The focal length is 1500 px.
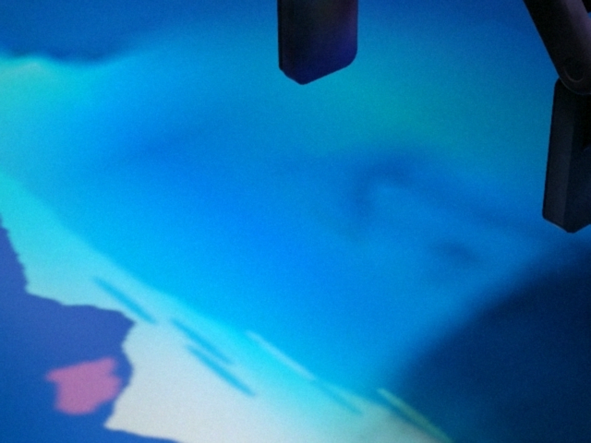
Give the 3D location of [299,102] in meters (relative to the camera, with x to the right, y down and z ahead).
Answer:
(0.002, -0.068, 0.853)

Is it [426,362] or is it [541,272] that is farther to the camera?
[541,272]

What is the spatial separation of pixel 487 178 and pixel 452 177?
0.018 meters

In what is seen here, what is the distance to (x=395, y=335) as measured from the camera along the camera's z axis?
2.217 ft

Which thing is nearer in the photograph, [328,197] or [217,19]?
[328,197]

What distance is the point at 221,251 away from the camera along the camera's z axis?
0.733 meters

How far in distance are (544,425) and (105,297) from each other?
0.702 feet

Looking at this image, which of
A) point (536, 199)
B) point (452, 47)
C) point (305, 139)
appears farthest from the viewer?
point (452, 47)

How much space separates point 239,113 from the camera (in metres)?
0.844

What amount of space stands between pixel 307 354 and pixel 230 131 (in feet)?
0.655

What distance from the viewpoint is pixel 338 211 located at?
2.493 ft

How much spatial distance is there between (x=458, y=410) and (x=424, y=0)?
401 millimetres

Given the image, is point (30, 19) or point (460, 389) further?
point (30, 19)

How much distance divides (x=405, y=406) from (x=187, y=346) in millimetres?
104

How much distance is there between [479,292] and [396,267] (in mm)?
43

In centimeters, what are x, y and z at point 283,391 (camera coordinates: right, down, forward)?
(-0.5, 7.3, 64.5)

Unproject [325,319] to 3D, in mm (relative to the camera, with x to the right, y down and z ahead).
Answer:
(14, 45, 686)

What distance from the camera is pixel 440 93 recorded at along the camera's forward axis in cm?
85.8

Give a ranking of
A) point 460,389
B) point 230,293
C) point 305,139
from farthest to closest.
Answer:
1. point 305,139
2. point 230,293
3. point 460,389

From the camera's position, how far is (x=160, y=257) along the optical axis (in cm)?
73.0

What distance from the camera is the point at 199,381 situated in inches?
25.67

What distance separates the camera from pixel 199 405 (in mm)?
639

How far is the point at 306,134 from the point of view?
0.824 meters
